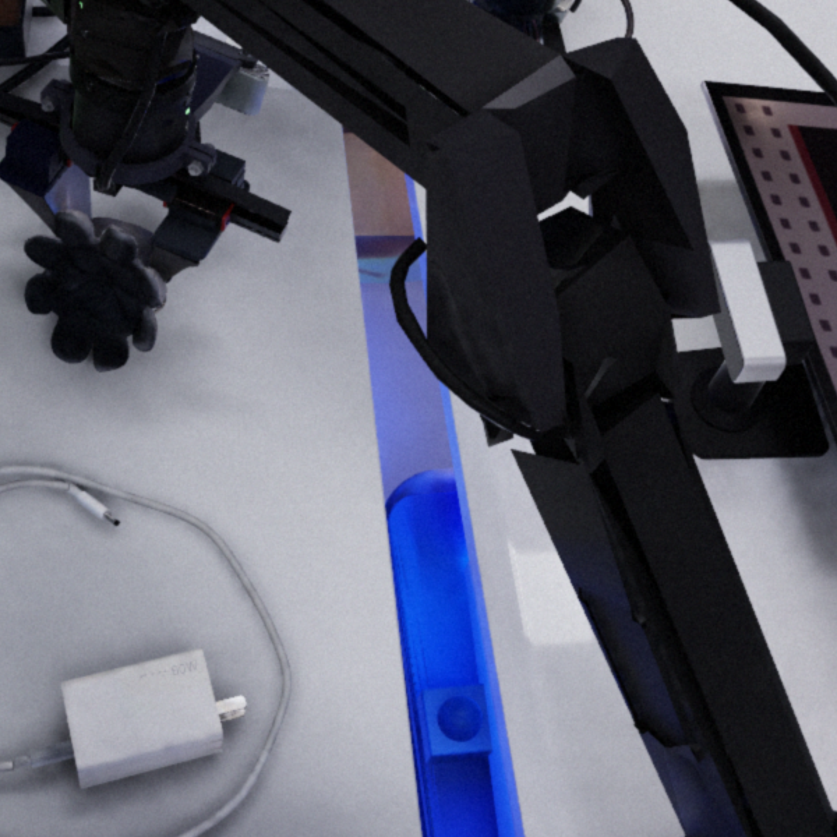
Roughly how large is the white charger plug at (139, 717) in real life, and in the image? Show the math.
Actual size ≈ 6.5 cm
Edge pixels: (71, 735), (214, 699)
Size in the image = sqrt((214 - 71)^2 + (735 - 699)^2) = 147 px
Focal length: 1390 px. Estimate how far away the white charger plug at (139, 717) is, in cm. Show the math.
Distance = focal length * actual size / size in the image = 1390 * 6.5 / 147 = 61.5 cm
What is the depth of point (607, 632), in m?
0.50
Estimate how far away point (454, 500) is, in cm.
142.8
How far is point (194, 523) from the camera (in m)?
0.71
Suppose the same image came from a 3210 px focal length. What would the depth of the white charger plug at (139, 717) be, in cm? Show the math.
Distance = focal length * actual size / size in the image = 3210 * 6.5 / 147 = 141.9 cm
